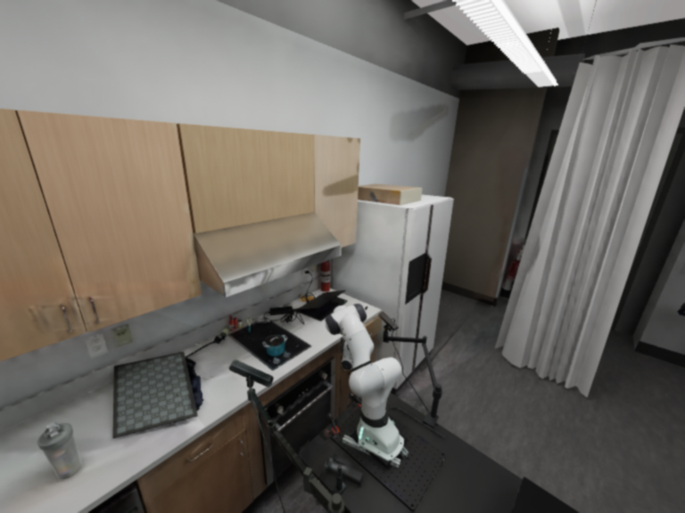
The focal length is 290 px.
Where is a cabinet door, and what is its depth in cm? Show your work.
Position in the image: (114, 280)
Endpoints: (96, 116), (157, 308)
Size in the image = √((157 - 96)² + (308 - 116)²) = 201 px
True size ≈ 76.1 cm
Depth = focal length · true size / size in the image = 290 · 76.1 / 201 = 109.8 cm
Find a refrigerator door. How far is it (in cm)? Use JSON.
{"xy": [439, 254], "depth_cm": 256.3}
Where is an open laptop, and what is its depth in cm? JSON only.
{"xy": [322, 301], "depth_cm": 223.0}
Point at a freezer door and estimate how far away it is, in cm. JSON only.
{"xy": [409, 302], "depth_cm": 229.7}
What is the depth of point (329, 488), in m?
1.191
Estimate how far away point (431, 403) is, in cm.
253.9
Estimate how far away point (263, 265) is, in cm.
139.2
